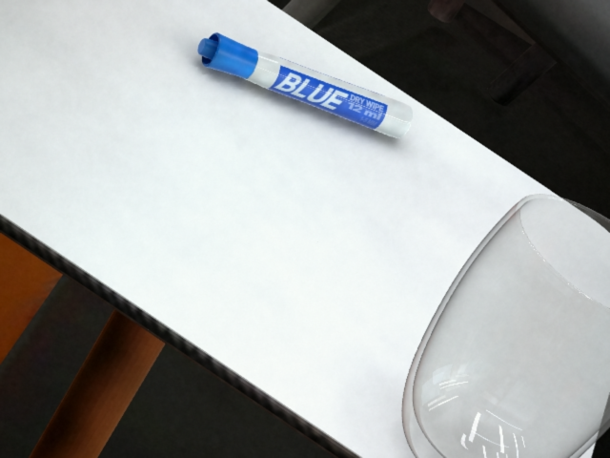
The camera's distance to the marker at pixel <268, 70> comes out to 123 centimetres.
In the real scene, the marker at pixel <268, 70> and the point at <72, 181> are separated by 19 centimetres, point to point.
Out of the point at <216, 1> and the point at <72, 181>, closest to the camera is the point at <72, 181>.
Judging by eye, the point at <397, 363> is 109 centimetres from the camera.
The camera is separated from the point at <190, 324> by 102 centimetres.
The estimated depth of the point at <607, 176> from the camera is 314 centimetres.
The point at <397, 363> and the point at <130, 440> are 104 centimetres apart.
